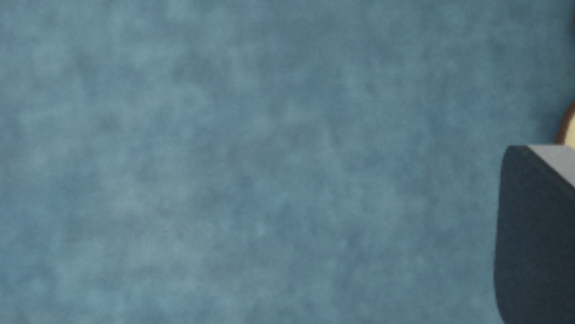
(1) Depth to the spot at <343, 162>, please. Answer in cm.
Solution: 36.6 cm.
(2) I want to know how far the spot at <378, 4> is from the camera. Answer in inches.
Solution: 14.0 in.
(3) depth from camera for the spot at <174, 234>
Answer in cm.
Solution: 36.2 cm.
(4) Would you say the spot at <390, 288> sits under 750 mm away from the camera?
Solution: Yes.
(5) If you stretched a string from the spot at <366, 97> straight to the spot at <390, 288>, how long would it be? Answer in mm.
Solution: 81 mm.
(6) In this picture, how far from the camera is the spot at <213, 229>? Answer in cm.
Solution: 36.4 cm.
